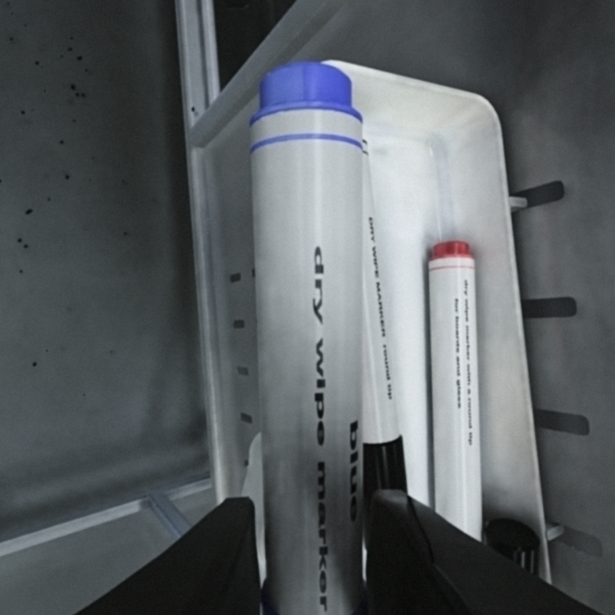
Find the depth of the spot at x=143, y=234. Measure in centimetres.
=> 72.6 centimetres
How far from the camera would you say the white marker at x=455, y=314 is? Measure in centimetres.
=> 15.3 centimetres
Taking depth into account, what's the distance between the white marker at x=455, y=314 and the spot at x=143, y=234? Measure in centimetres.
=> 68.4 centimetres
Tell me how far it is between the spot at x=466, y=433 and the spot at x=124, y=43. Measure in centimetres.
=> 86.7 centimetres
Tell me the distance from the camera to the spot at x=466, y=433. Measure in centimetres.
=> 15.0 centimetres
